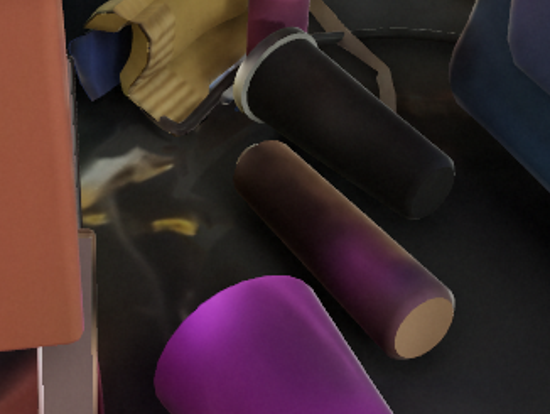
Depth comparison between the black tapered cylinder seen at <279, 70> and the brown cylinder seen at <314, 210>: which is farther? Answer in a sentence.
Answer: From the camera's viewpoint, the farther of the black tapered cylinder seen at <279, 70> and the brown cylinder seen at <314, 210> is the black tapered cylinder.
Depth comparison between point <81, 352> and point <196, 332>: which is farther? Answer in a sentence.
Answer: From the camera's viewpoint, the farther of point <81, 352> and point <196, 332> is point <196, 332>.
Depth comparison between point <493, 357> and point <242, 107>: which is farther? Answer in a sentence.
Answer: From the camera's viewpoint, the farther of point <493, 357> and point <242, 107> is point <242, 107>.
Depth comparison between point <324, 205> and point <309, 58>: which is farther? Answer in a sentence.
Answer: From the camera's viewpoint, the farther of point <324, 205> and point <309, 58> is point <309, 58>.
